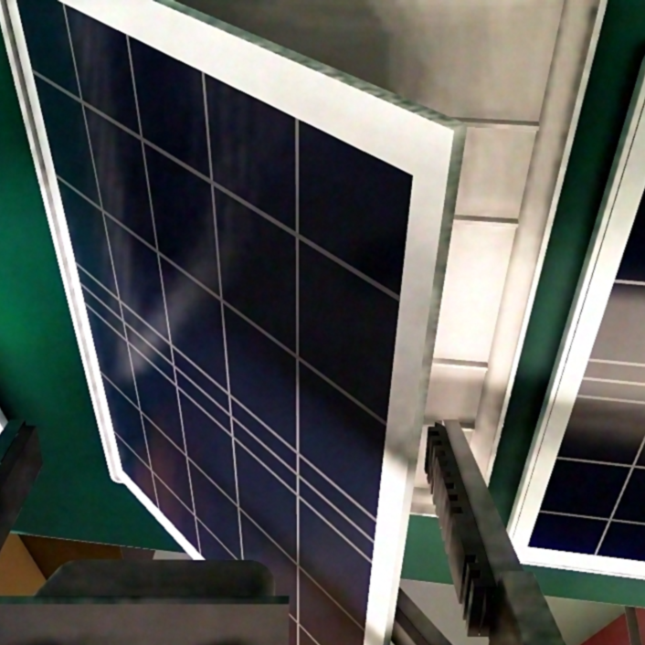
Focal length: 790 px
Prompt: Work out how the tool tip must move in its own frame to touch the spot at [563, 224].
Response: right: 99 mm, up: 29 mm and forward: 81 mm

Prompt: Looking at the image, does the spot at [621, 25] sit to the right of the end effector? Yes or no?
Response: yes

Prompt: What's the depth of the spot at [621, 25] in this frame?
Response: ~207 mm

